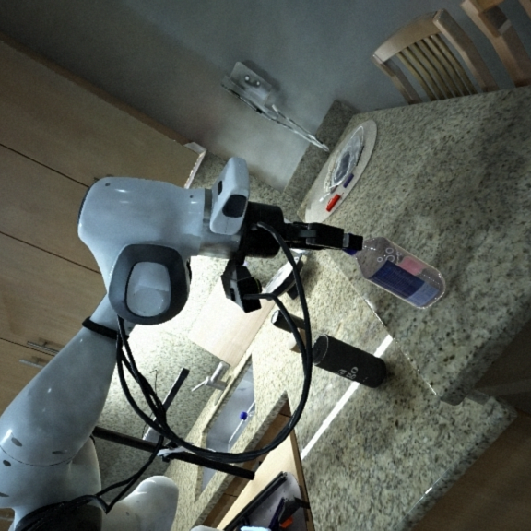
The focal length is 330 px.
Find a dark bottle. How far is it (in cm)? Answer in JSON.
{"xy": [339, 352], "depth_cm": 70.9}
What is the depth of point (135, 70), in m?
1.302
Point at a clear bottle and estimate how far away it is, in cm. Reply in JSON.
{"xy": [398, 267], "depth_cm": 49.2}
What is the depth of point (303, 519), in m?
0.851
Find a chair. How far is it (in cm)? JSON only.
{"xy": [382, 53], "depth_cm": 123.0}
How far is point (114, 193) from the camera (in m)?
0.361
